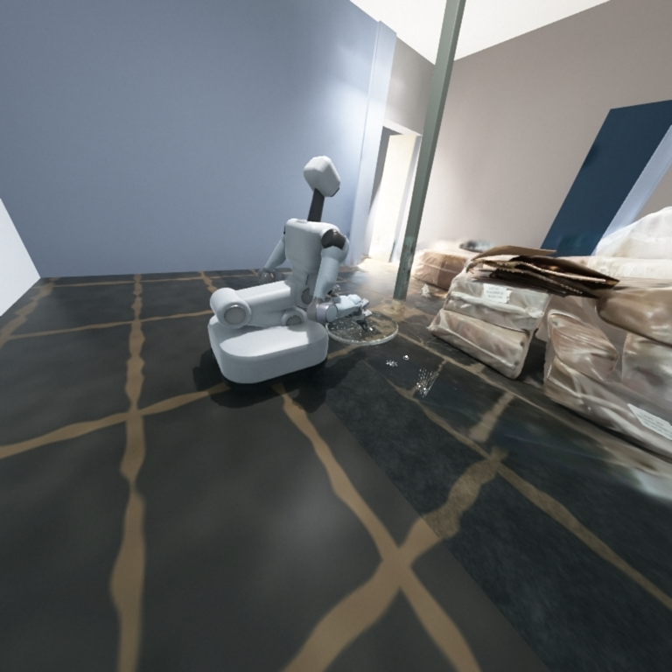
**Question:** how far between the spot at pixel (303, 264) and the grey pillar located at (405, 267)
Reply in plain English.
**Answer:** The distance from the spot at pixel (303, 264) to the grey pillar located at (405, 267) is 4.5 feet.

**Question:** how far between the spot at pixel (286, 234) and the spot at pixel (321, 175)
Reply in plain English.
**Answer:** The distance from the spot at pixel (286, 234) to the spot at pixel (321, 175) is 1.1 feet.

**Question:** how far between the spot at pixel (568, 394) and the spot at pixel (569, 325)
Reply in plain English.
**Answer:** The distance from the spot at pixel (568, 394) to the spot at pixel (569, 325) is 1.4 feet.

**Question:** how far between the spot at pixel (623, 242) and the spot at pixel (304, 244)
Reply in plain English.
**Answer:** The distance from the spot at pixel (623, 242) to the spot at pixel (304, 244) is 7.1 feet.

